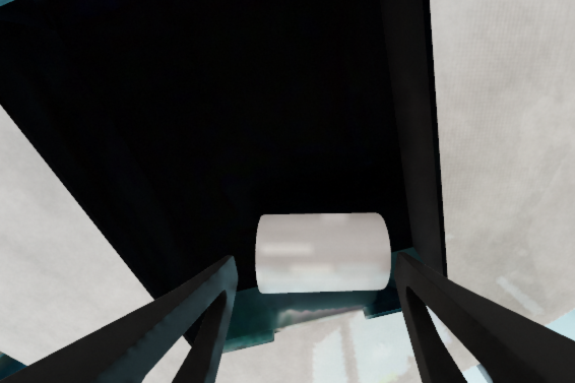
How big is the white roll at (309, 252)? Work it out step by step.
Actual span ≈ 5.9 cm
Edge pixels: (255, 254), (390, 251)
Span in the image = √((390 - 255)² + (254 - 251)²) = 135 px
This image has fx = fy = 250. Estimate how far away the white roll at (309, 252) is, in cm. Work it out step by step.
Depth = focal length × actual span / span in the image = 250 × 5.9 / 135 = 10.9 cm
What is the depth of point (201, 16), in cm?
9.9
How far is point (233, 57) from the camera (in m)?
0.11
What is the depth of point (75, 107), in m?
0.10
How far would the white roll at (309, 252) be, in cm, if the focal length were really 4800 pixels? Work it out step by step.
Depth = focal length × actual span / span in the image = 4800 × 5.9 / 135 = 209.8 cm
